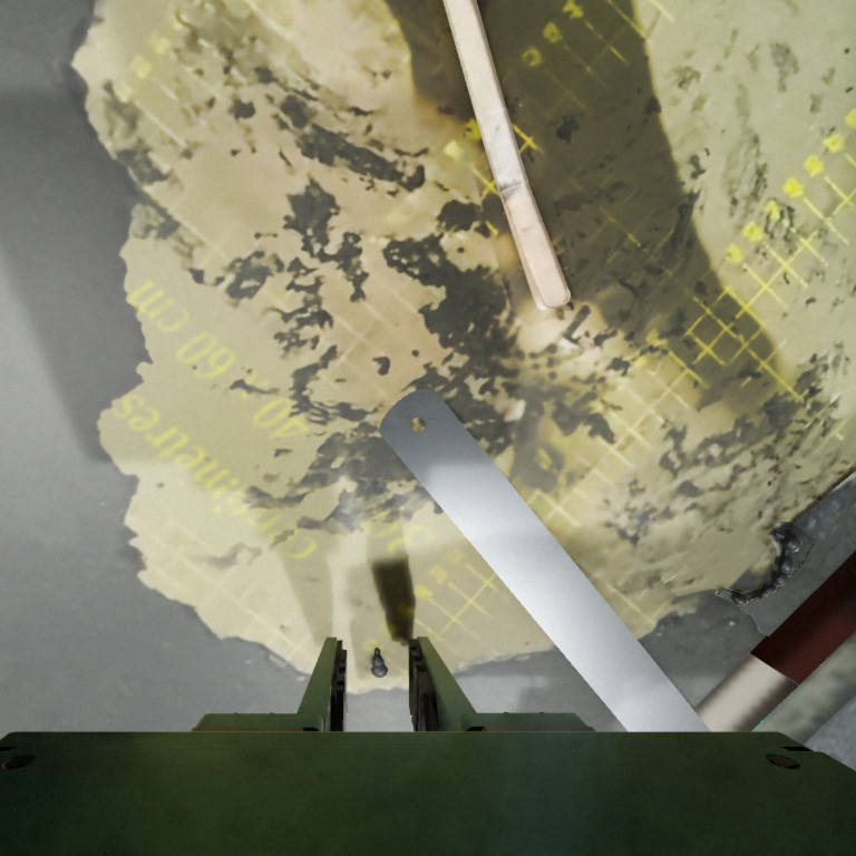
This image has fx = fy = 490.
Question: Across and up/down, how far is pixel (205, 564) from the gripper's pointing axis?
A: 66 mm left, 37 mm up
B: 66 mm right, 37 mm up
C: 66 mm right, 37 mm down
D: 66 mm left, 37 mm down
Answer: A: 66 mm left, 37 mm up

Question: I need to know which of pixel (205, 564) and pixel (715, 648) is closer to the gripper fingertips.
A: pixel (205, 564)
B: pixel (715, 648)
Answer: A: pixel (205, 564)

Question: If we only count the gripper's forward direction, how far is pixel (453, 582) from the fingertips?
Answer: 10 mm

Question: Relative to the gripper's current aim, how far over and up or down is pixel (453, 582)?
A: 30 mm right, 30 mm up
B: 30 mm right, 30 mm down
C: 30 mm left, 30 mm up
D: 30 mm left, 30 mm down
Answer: A: 30 mm right, 30 mm up

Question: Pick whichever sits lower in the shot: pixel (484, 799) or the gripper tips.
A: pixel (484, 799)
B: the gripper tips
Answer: A: pixel (484, 799)

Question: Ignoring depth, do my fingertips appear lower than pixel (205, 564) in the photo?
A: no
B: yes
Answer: B: yes

